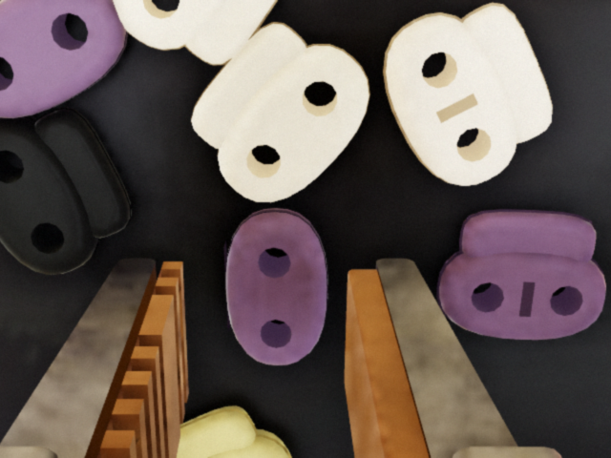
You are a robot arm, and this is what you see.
- Between the purple oval disc located at 289,283 and the white stopper located at 491,77, which sits closer to the tool tip?
- Pretty sure it's the purple oval disc.
- how much to nudge the hand left or right for the black stopper located at 70,192
Report lengths in mm.
- My estimate is 22mm left.
- Horizontal alignment with the surface at 563,5 requires moving which way, left or right?
- My answer: right.
- I need the offset from my fingertips to the surface at 309,273 along my own left/right, up/down and forward/back axes. Report lengths in mm.
- That's 5mm right, 3mm up and 7mm forward.
